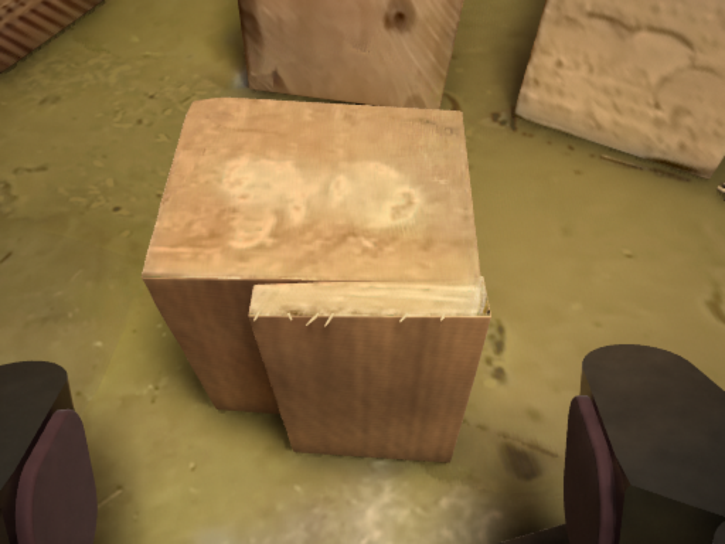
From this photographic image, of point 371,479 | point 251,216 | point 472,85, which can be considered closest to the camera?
point 251,216

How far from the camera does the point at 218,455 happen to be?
227mm

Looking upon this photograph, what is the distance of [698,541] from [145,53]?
0.287 meters

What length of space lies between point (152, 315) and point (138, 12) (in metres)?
0.156

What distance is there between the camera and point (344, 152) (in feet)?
0.622

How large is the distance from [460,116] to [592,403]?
0.301ft

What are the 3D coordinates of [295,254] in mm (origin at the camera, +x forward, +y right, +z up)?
(169, -15, 4)

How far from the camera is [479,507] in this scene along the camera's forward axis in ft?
0.719

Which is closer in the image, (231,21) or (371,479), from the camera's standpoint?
(371,479)

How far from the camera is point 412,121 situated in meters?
0.197

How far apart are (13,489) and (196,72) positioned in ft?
0.752

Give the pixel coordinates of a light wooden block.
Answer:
[337, 303]

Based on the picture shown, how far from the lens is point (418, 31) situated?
273mm

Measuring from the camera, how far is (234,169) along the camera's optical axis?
18.5 cm

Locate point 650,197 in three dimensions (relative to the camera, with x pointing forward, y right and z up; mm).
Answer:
(283, 107, 28)

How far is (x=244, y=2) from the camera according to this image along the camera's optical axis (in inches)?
10.72

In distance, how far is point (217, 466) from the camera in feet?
0.737

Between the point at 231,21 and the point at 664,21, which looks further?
the point at 231,21
